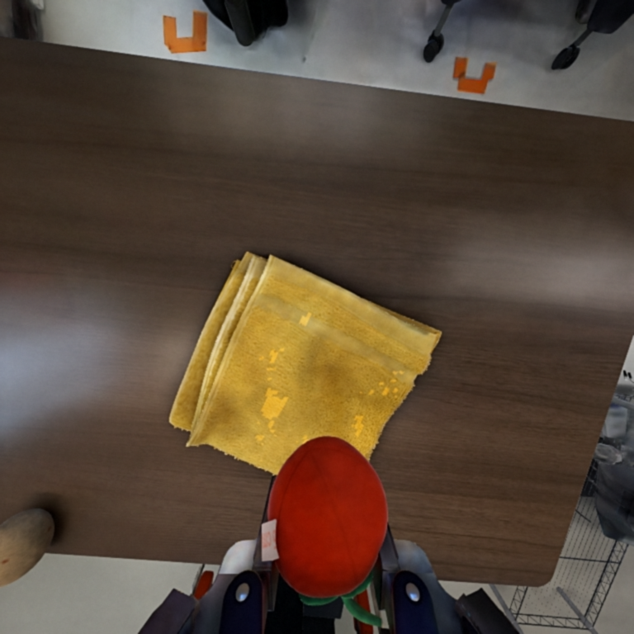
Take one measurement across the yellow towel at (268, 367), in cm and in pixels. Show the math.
Real size ≈ 17.3 cm
Edges: (199, 337), (387, 420)
Size in the image = √((387 − 199)² + (420 − 337)²) = 206 px
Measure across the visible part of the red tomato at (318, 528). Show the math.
Real size ≈ 4.7 cm
Edges: (261, 525), (385, 533)
Size in the image = √((385 − 261)² + (533 − 525)²) = 124 px
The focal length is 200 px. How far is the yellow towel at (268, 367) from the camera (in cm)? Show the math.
Distance from the camera = focal length × real size / size in the image = 200 × 17.3 / 206 = 16.8 cm
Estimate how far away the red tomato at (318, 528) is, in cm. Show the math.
Distance from the camera = focal length × real size / size in the image = 200 × 4.7 / 124 = 7.6 cm
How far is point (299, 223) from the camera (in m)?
0.164
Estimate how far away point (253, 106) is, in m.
0.152
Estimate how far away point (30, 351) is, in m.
0.177
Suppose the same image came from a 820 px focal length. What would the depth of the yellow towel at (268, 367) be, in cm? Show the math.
Distance from the camera = focal length × real size / size in the image = 820 × 17.3 / 206 = 68.9 cm
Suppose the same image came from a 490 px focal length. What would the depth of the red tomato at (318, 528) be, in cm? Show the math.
Distance from the camera = focal length × real size / size in the image = 490 × 4.7 / 124 = 18.6 cm
